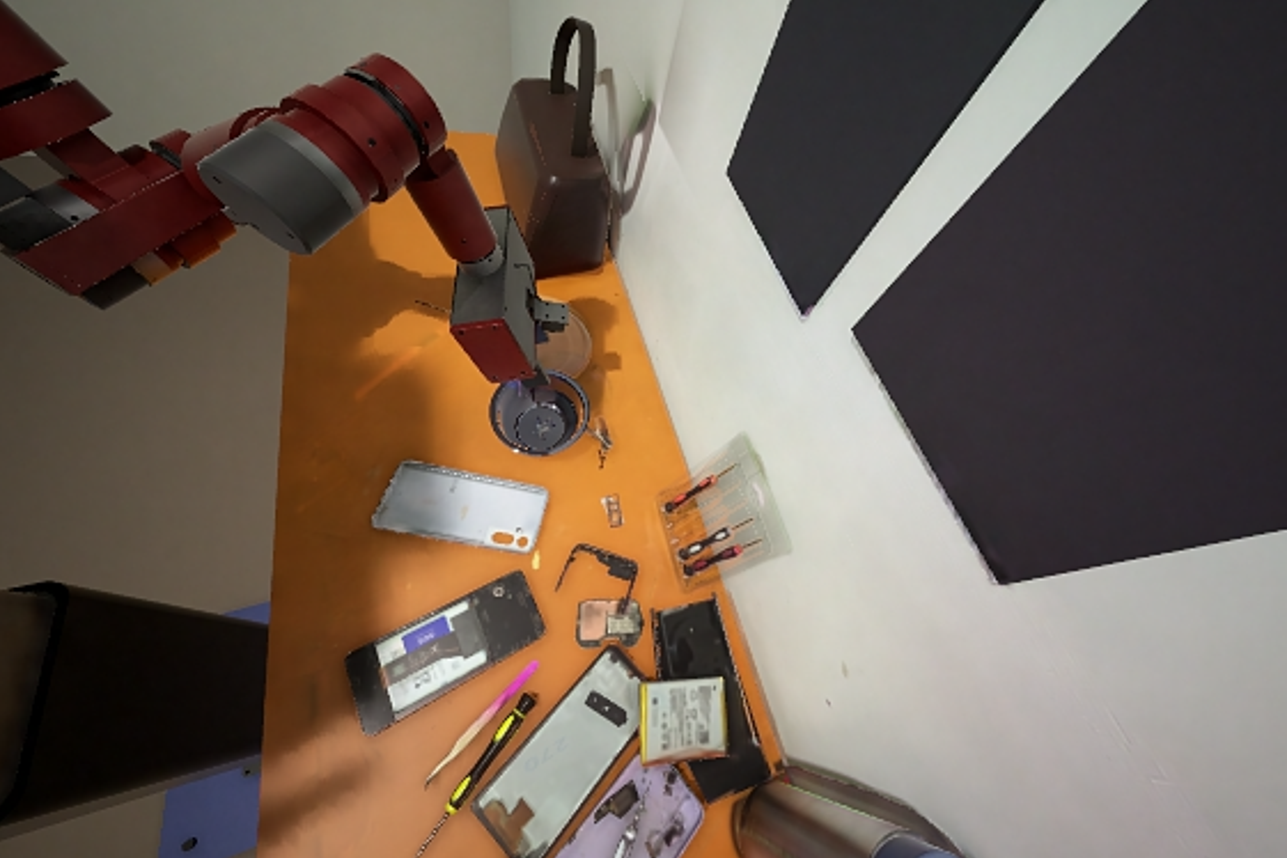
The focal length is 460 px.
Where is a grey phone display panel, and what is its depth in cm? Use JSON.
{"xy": [556, 774], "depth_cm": 42.9}
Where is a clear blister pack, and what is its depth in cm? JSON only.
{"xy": [719, 533], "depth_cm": 50.1}
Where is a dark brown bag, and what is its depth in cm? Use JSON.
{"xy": [542, 180], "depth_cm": 63.0}
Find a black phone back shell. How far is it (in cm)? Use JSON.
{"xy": [696, 638], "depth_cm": 52.4}
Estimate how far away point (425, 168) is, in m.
0.317
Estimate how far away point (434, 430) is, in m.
0.563
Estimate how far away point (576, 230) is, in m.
0.691
